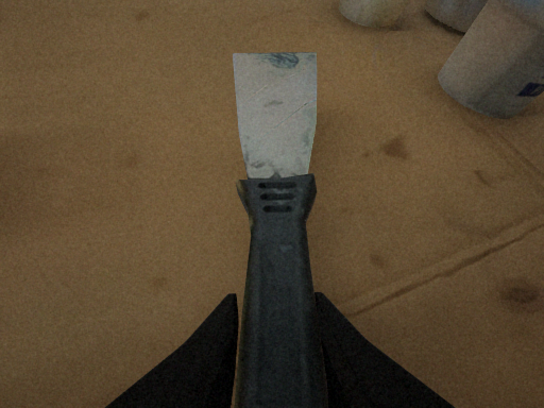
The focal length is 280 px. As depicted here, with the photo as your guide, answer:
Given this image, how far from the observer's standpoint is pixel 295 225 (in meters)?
0.10

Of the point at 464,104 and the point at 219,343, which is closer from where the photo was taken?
the point at 219,343

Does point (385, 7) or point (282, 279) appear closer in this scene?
point (282, 279)

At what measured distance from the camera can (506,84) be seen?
20.3 cm

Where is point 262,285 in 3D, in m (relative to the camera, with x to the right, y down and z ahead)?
(-0.003, 0.027, 0.093)

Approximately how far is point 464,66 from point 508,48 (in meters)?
0.03

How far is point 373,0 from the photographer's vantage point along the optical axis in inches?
10.39

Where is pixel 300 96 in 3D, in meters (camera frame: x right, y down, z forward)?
(0.015, -0.057, 0.147)

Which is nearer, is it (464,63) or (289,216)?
(289,216)

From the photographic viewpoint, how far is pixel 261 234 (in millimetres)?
103

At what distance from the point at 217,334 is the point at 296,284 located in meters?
0.03

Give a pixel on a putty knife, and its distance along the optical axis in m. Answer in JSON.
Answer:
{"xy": [286, 114], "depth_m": 0.141}

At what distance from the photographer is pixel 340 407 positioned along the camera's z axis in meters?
0.08

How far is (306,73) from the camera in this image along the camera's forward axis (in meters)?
0.16

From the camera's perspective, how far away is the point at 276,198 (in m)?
0.11

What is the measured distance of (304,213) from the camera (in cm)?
10.9

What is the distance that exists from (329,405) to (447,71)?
0.854 feet

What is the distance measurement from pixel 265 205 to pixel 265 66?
3.75 inches
